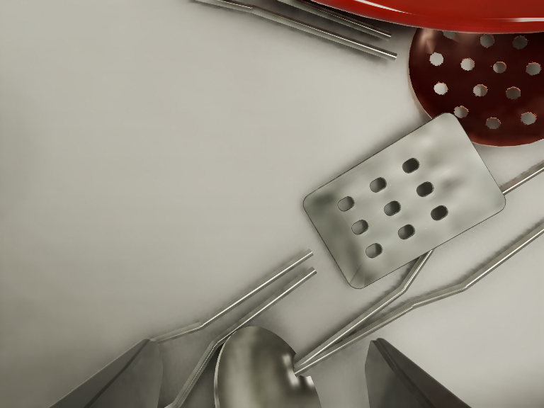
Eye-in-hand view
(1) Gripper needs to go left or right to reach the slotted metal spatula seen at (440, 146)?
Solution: Right.
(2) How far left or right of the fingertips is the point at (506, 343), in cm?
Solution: Right: 6.4 cm.
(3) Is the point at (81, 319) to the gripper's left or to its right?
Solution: Left.
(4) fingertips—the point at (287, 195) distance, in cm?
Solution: 4.3 cm.
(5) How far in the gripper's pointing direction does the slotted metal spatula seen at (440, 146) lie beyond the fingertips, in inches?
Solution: 1.9 in.
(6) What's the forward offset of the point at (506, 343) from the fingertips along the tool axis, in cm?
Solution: 1.7 cm.
